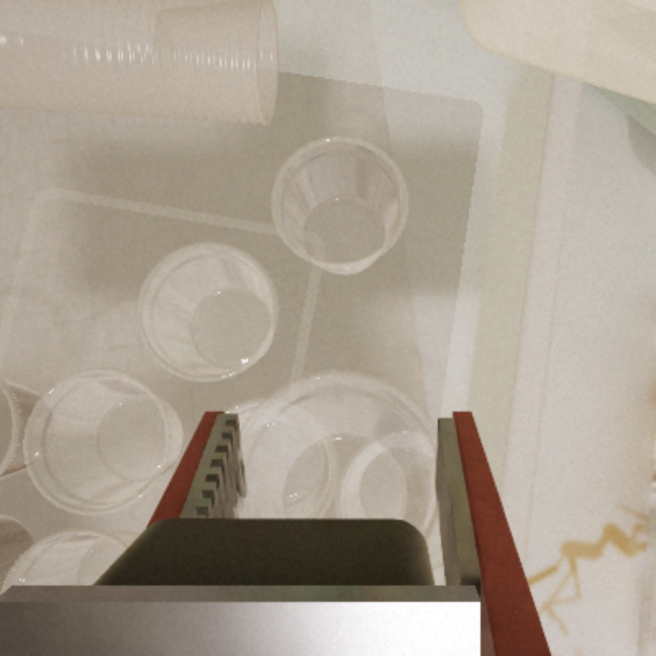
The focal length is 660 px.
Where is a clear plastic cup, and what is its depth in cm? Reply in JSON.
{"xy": [228, 327], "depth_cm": 24.5}
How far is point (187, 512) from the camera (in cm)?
10.6
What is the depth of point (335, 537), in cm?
5.0
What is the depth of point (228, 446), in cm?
12.2
